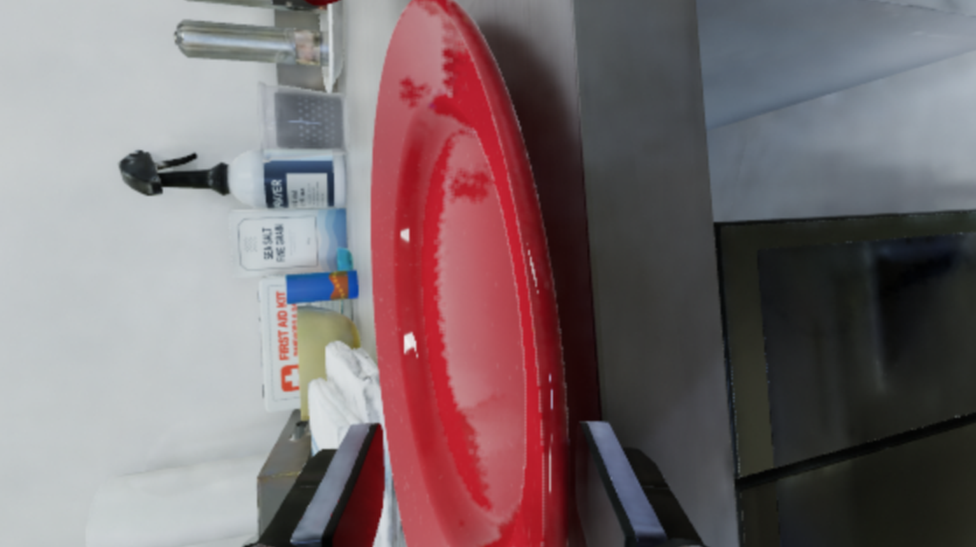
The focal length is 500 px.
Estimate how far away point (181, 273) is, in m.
0.802
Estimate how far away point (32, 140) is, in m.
0.744
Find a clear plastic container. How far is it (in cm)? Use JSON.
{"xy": [308, 135], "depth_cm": 67.3}
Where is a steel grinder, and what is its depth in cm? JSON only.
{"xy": [301, 46], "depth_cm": 73.9}
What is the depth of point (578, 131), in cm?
12.8
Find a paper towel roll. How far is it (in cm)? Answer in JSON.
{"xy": [198, 500], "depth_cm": 68.5}
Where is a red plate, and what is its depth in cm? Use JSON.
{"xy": [464, 151], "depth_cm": 20.9}
